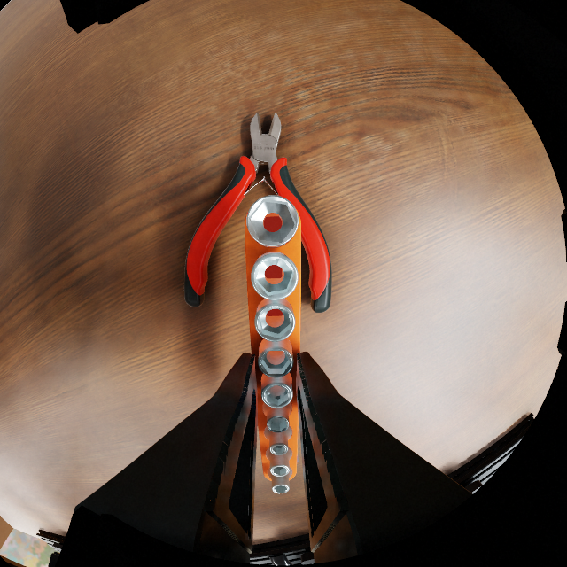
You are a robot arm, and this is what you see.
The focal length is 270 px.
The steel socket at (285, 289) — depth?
Somewhere near 8.5 centimetres.
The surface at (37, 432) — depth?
Somewhere near 16.7 centimetres.
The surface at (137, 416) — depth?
Somewhere near 16.4 centimetres.
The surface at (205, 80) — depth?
Somewhere near 12.4 centimetres.
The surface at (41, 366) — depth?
Somewhere near 15.3 centimetres.
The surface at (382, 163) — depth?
Somewhere near 13.9 centimetres.
